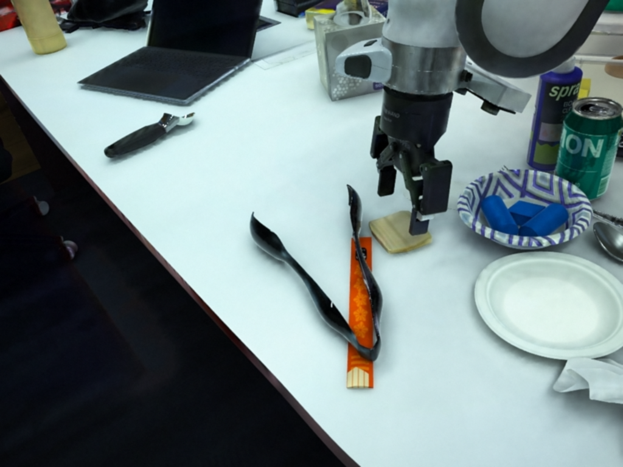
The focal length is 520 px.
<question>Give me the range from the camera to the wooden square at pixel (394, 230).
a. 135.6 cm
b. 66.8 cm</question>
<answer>b. 66.8 cm</answer>
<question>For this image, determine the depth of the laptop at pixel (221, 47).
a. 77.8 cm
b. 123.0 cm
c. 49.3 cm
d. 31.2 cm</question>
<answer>b. 123.0 cm</answer>
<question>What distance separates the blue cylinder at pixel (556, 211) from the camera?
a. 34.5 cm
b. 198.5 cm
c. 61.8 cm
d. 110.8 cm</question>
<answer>c. 61.8 cm</answer>
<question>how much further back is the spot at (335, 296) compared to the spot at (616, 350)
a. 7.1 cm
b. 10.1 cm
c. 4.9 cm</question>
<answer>b. 10.1 cm</answer>
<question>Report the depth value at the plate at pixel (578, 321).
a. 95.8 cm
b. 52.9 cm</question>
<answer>b. 52.9 cm</answer>
